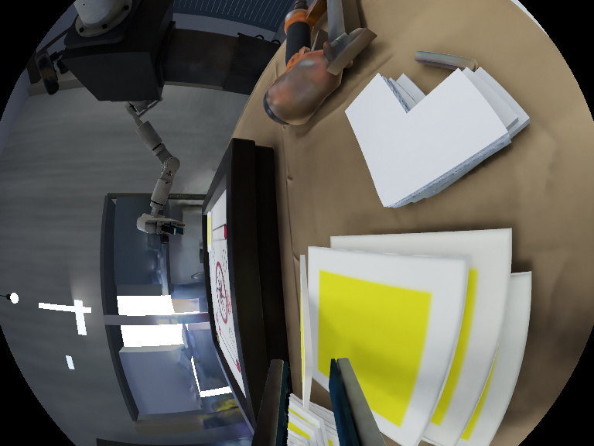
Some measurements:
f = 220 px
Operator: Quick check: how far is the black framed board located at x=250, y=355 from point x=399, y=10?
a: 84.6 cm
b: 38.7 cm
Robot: b
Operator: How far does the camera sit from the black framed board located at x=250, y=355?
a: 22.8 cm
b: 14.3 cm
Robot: a
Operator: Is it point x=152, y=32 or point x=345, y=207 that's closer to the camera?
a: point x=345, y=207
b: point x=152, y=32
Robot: a
